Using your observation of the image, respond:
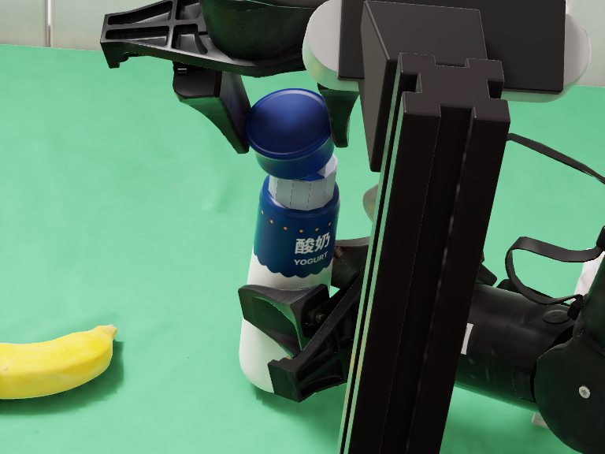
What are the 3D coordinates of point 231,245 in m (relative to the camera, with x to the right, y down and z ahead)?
(-0.049, 0.013, 1.127)

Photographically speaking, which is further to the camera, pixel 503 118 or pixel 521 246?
pixel 521 246

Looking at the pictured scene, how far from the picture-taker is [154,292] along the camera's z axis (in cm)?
108.3

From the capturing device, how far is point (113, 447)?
3.200 ft

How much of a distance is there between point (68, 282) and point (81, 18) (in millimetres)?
279

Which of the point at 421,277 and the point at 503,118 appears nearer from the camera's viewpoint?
the point at 503,118

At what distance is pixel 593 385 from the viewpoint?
789 mm

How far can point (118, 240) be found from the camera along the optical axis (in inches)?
44.12

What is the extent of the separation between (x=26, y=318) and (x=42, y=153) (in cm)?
17.3

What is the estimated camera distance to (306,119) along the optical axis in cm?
86.5

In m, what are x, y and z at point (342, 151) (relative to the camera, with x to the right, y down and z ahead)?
(0.029, -0.056, 1.222)

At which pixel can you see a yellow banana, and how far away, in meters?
[42, 364], 0.978 meters

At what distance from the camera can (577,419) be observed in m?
0.81

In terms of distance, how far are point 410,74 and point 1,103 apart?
0.80 meters

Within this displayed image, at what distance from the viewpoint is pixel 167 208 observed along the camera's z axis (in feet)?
3.78

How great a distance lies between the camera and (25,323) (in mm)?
1049

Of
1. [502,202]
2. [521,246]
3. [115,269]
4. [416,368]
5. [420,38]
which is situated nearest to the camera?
[420,38]

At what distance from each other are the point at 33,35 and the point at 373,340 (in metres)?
0.83
